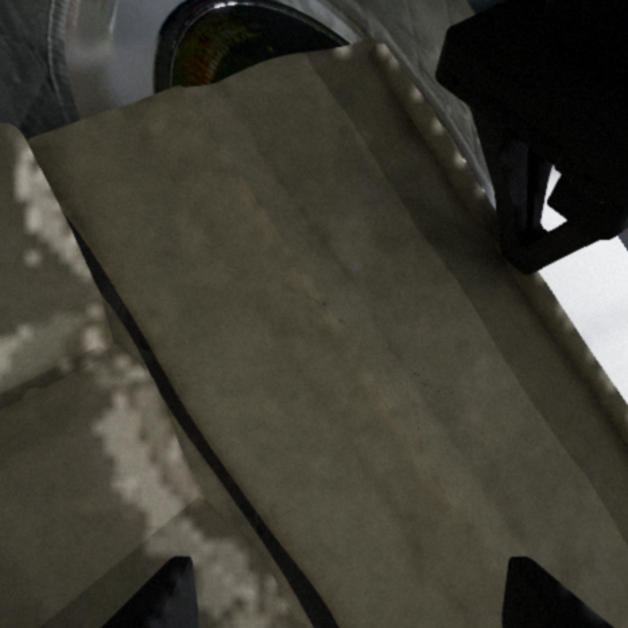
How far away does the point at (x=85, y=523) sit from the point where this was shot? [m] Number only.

0.170

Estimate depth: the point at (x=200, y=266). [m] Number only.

0.223

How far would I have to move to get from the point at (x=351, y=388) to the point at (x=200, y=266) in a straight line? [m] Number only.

0.066

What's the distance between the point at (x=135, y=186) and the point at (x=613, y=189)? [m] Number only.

0.145

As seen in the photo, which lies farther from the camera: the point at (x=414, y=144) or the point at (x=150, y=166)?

point at (x=414, y=144)

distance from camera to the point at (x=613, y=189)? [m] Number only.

0.162

